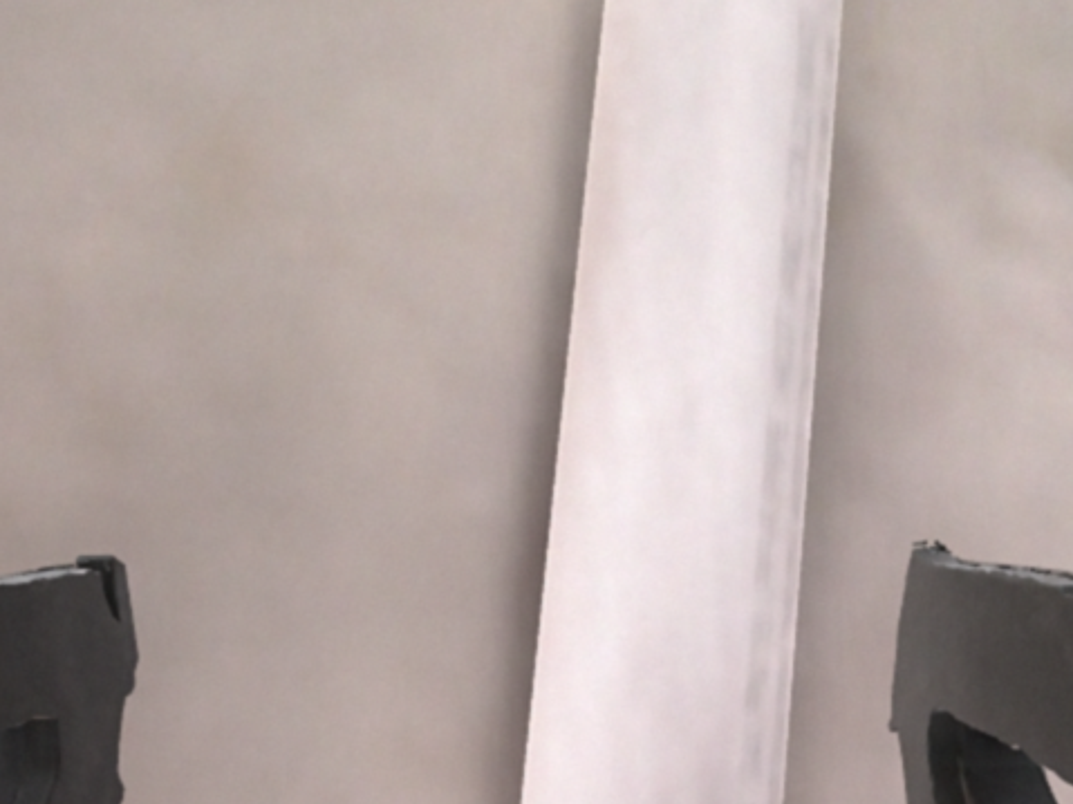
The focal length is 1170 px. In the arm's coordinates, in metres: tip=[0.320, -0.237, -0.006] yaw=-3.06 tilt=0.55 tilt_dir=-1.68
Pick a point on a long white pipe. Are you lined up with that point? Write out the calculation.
Long white pipe: at (646, 632)
Where the gripper would land: (495, 641)
Error right in the picture ~ 0.016 m
Error up in the picture ~ 0.001 m
Picture right, in the arm's axes = (cos(yaw), sin(yaw)) = (cos(-3.06), sin(-3.06)) = (-0.997, -0.082)
Picture up, in the arm's axes = (-sin(yaw), cos(yaw)) = (0.082, -0.997)
Move = error right * picture right + error up * picture up = 0.016 * (-0.997, -0.082) + 0.001 * (0.082, -0.997) = (-0.016, -0.002) m
Target = tip + move = (0.320, -0.237) + (-0.016, -0.002) = (0.304, -0.239) m
Length of the move = sqrt((-0.016)**2 + (-0.002)**2) = 0.016 m
Lined up (within 0.02 m)? 0.016 < 0.02, so yes
